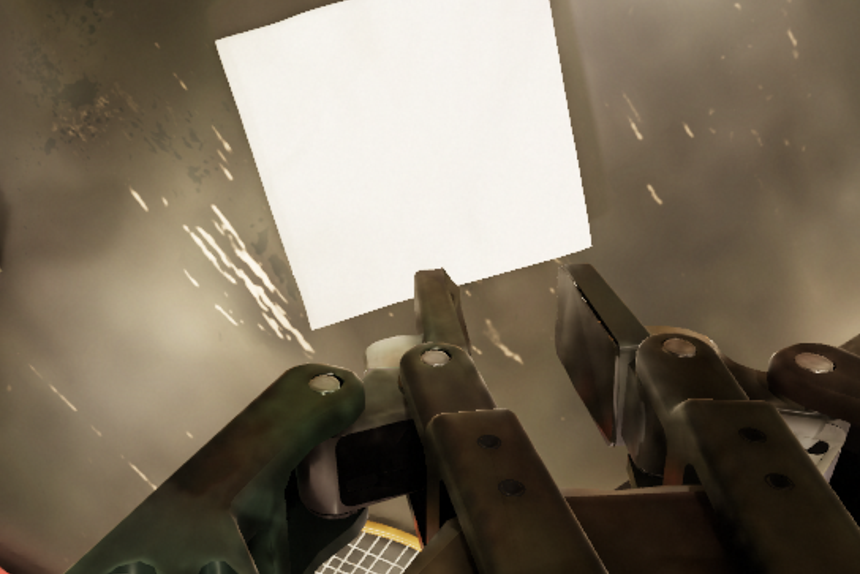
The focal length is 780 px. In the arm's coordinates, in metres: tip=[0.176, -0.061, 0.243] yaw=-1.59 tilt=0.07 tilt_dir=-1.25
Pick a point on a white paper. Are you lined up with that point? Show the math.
White paper: pixel (486, 165)
Where the gripper would land: (375, 112)
Gap right in the picture: about 0.060 m
Gap up in the picture: about -0.031 m
Picture right, in the arm's axes = (cos(yaw), sin(yaw)) = (cos(-1.59), sin(-1.59)) = (-0.019, -1.000)
Picture up, in the arm's axes = (-sin(yaw), cos(yaw)) = (1.000, -0.019)
Move = gap right * picture right + gap up * picture up = 0.060 * (-0.019, -1.000) + (-0.031) * (1.000, -0.019) = (-0.032, -0.059) m
Goal = tip + move = (0.176, -0.061) + (-0.032, -0.059) = (0.144, -0.120) m
Length of the move = sqrt((-0.032)^2 + (-0.059)^2) = 0.067 m
Lined up (within 0.02 m)? 0.067 >= 0.02, so no
